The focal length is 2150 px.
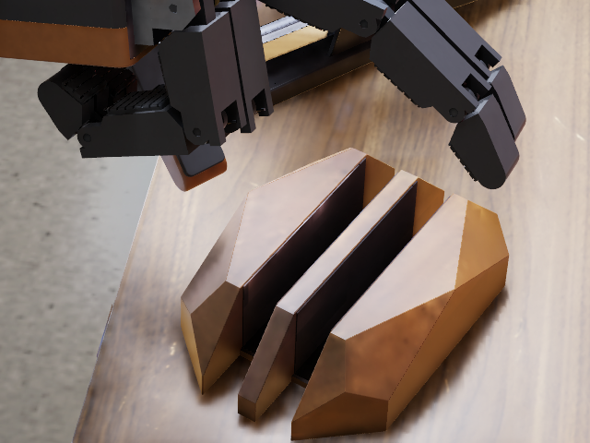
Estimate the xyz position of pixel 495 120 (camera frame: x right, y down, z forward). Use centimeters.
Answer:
(8.4, -4.2, 89.6)

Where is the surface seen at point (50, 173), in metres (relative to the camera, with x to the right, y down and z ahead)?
(-0.276, -0.055, 2.421)

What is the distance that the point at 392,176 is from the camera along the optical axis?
3.738 ft

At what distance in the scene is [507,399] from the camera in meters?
1.04

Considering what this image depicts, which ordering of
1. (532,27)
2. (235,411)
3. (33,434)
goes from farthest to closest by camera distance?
(33,434), (532,27), (235,411)

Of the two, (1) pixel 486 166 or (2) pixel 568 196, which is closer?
(1) pixel 486 166

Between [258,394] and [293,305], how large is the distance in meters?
0.04

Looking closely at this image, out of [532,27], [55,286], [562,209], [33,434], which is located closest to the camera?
[562,209]

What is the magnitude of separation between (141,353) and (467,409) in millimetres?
162

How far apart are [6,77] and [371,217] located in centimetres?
153.2

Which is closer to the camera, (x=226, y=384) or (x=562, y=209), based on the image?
(x=226, y=384)

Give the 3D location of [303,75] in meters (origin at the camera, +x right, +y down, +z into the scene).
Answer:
(0.005, -0.081, 1.194)

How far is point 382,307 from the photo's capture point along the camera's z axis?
40.08 inches

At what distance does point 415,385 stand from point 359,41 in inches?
10.03

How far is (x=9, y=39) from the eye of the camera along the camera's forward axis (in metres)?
0.87

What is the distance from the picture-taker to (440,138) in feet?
3.86

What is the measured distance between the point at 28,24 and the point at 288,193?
243mm

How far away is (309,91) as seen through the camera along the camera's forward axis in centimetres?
120.2

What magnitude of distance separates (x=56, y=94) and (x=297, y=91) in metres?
0.33

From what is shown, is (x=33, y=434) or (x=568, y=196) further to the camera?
(x=33, y=434)

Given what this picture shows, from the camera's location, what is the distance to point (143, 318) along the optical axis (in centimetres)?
107.3

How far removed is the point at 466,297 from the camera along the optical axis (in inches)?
41.32

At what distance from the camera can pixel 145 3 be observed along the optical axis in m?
0.85
